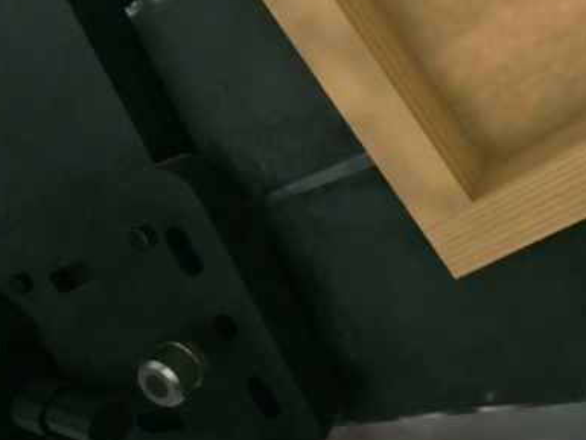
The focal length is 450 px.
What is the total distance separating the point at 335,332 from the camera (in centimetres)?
11.2

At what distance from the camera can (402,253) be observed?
93mm

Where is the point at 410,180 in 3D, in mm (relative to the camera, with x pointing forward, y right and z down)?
(57, 17, -5)

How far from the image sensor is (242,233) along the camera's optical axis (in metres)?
0.096

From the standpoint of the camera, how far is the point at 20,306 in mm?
136

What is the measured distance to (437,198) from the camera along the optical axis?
0.182 feet

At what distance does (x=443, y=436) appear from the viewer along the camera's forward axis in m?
0.113

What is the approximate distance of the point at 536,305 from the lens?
3.23 inches

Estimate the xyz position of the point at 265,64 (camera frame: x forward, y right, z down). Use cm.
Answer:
(9.0, -0.3, -3.1)

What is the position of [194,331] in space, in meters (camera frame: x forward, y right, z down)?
(0.106, -0.017, 0.022)

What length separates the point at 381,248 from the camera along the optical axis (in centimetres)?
9.6

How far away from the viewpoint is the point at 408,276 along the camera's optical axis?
95 millimetres
